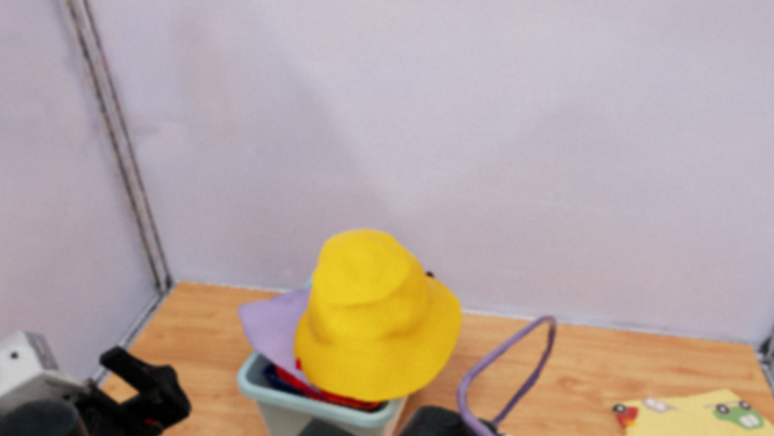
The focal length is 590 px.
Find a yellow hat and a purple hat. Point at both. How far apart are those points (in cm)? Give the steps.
Yellow hat: at (353, 309), depth ≈ 70.6 cm
Purple hat: at (272, 324), depth ≈ 77.9 cm
Difference across the image ≈ 12.4 cm
Depth difference = 77.9 - 70.6 = 7.3 cm
Distance = sqrt(difference across the image^2 + depth difference^2) = sqrt(12.4^2 + 7.3^2) = 14.4 cm
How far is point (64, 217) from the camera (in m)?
0.899
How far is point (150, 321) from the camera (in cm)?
102.3
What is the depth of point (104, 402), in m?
0.523
